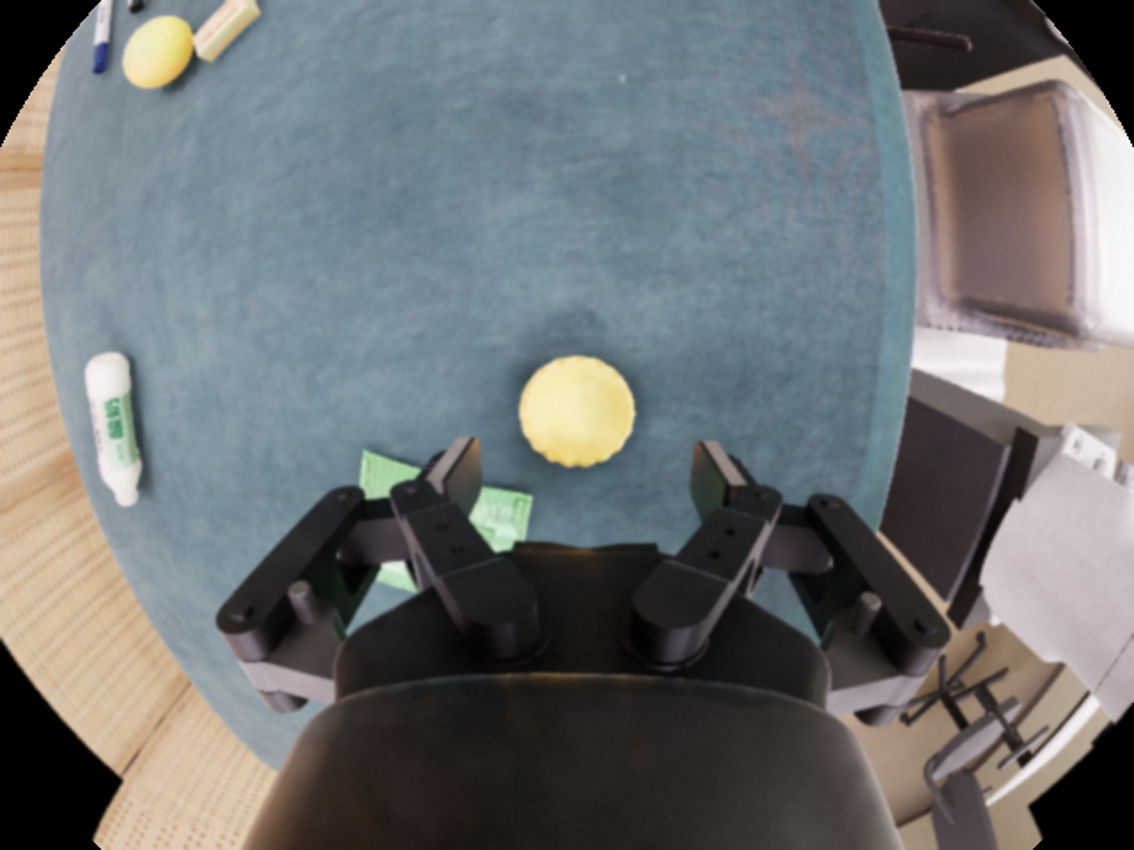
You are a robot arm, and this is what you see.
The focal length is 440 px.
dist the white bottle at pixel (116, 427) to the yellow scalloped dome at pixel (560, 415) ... 0.315 m
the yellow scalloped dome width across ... 0.047 m
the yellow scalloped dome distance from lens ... 0.195 m
